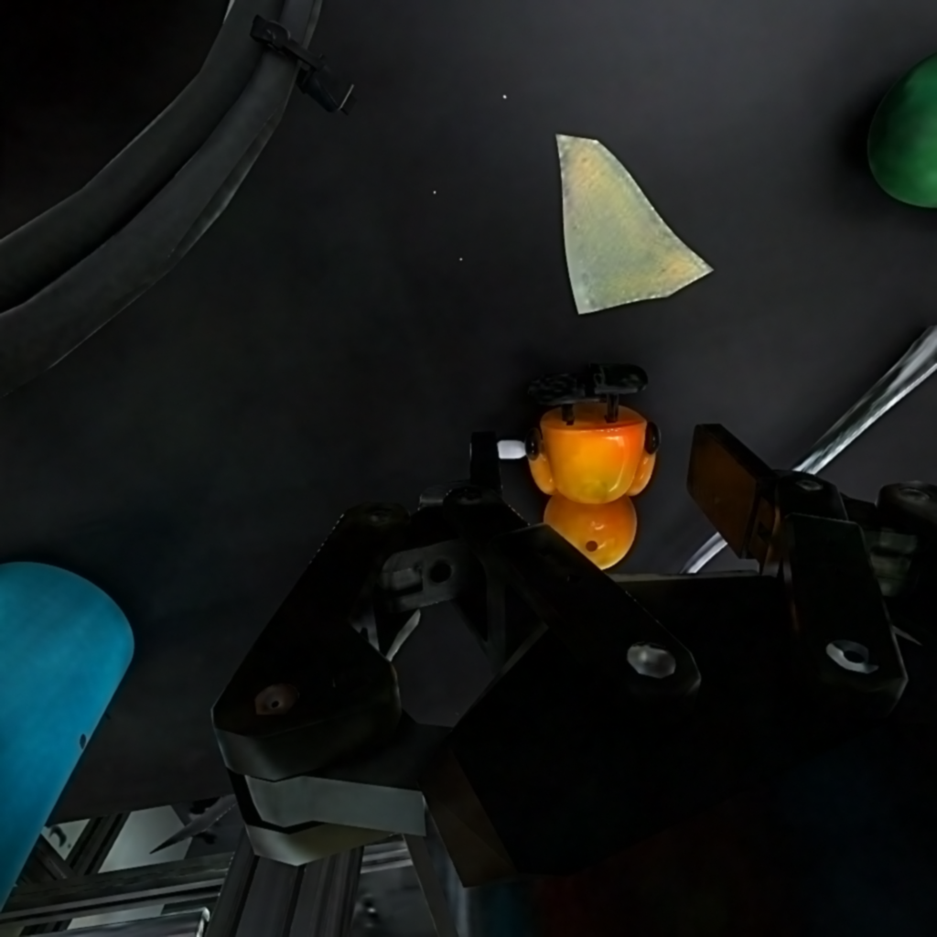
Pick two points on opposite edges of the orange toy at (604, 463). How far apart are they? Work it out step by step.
True size ≈ 3.9 cm
Edge pixels: (524, 441), (650, 476)
Apparent size = √((650 - 524)² + (476 - 441)²) = 131 px
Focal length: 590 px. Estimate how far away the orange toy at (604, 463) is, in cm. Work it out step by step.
Depth = focal length · true size / apparent size = 590 · 3.9 / 131 = 17.6 cm
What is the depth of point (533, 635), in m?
0.10
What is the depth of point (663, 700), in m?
0.07
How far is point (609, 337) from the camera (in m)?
0.18
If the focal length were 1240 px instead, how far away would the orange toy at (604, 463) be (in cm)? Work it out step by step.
Depth = focal length · true size / apparent size = 1240 · 3.9 / 131 = 36.9 cm
